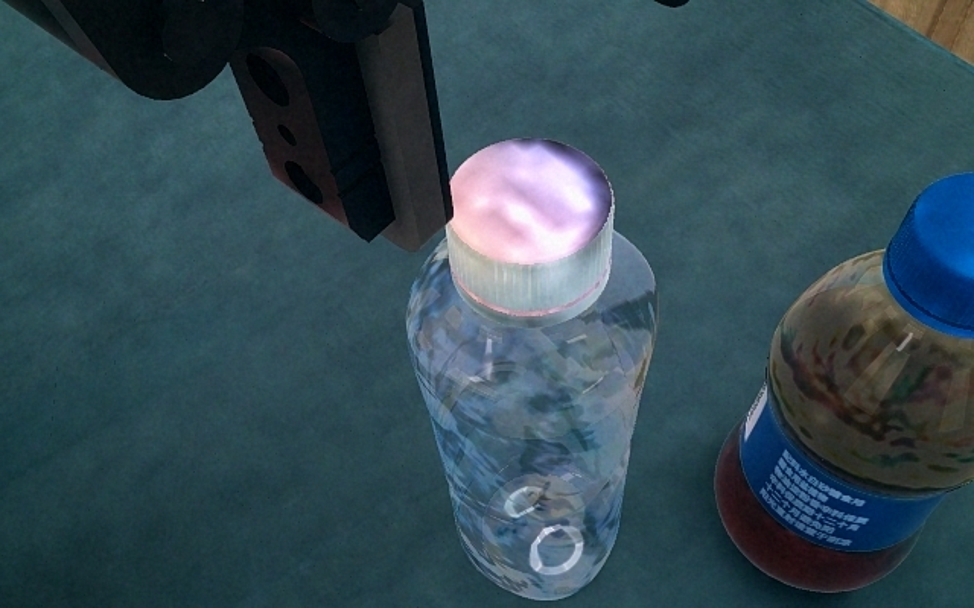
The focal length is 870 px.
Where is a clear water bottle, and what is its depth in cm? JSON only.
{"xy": [551, 400], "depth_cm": 17.0}
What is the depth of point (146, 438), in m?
0.33
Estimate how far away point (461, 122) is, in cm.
41.9
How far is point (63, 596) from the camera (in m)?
0.30
